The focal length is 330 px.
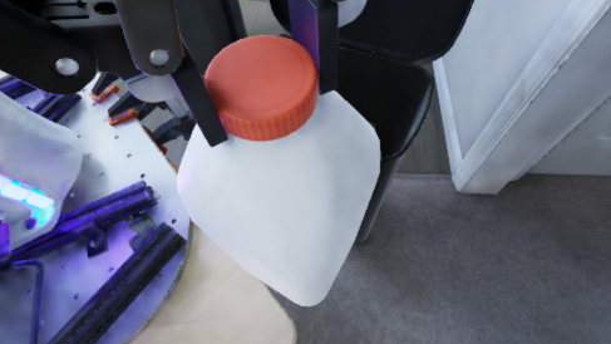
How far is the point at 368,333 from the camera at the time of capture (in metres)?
0.99

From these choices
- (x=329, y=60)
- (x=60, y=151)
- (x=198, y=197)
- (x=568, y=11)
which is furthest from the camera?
(x=568, y=11)

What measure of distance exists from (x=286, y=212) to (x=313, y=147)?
27 mm

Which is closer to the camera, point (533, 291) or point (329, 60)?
point (329, 60)

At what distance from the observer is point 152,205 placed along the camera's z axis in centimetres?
38.3

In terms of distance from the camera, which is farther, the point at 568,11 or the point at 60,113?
the point at 568,11

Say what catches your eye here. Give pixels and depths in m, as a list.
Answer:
- milk jug [296,215]: 0.131 m

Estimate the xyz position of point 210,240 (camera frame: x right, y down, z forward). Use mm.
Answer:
(-109, 77, 377)

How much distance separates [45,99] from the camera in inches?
17.50

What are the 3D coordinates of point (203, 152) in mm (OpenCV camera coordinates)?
(-41, -8, 131)

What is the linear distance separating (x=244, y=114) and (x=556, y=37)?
0.74m

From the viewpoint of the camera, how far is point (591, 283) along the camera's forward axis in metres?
1.01

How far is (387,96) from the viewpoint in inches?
30.03

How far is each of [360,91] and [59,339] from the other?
0.69 metres

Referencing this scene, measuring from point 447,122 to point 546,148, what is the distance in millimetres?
324

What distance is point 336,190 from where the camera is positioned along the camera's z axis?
138 millimetres

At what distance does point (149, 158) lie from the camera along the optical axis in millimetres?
417

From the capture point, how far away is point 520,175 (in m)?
1.13
